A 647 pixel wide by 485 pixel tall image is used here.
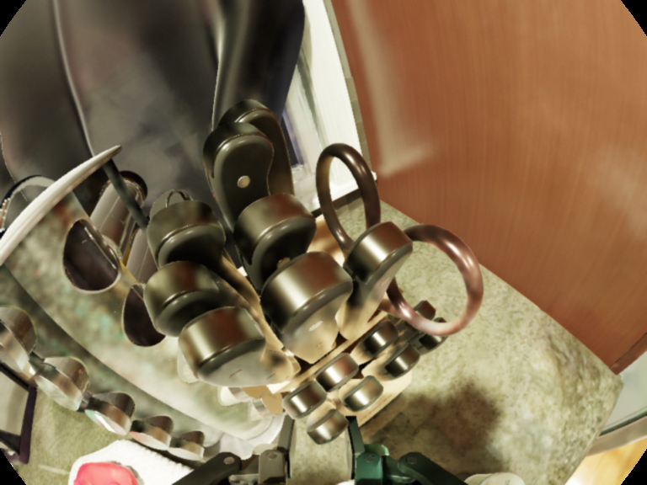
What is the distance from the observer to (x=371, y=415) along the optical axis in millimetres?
255

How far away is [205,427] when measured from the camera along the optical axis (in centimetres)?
23.5

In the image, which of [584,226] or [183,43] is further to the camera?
[183,43]

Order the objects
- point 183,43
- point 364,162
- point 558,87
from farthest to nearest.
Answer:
point 183,43 > point 558,87 > point 364,162

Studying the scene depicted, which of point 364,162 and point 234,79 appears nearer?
point 364,162

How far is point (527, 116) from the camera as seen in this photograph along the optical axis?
200 mm

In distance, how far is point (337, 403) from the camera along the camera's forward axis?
7.49 inches

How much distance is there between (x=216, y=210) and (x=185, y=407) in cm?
29.4

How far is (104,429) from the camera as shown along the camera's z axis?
28.5cm

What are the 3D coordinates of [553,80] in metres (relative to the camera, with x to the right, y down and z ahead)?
(0.220, -0.155, 0.150)

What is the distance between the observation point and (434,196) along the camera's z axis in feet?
1.39

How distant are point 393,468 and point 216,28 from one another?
1.592 ft

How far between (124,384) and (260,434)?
172 mm

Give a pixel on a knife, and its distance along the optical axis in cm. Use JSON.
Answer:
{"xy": [325, 421], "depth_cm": 10.1}

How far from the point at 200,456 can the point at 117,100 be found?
0.47m

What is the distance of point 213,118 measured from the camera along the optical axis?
26.6 centimetres

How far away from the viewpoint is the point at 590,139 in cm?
14.4

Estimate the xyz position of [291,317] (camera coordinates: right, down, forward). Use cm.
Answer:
(-0.8, 1.8, 6.2)
